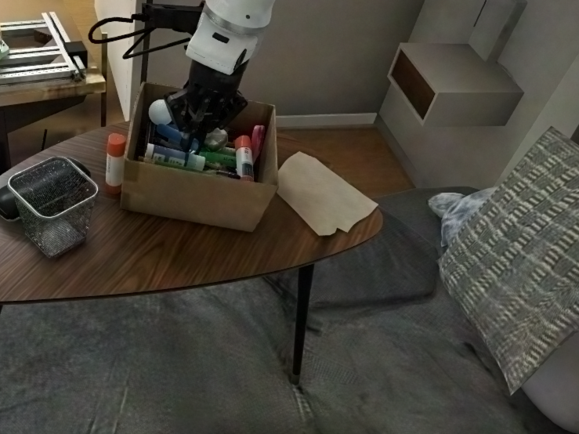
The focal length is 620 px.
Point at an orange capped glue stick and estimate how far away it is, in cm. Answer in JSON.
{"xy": [244, 163], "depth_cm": 100.7}
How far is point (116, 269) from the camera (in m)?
0.916
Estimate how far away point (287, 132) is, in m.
2.777
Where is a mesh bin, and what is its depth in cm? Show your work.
Position in the image: (64, 243)
Endpoints: (39, 162), (78, 245)
Size in pixels = √((78 - 39)² + (245 - 162)²) = 92 px
True size ≈ 13.2 cm
Depth = focal length × true size / size in pixels = 620 × 13.2 / 92 = 89.0 cm
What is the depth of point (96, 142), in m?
1.083
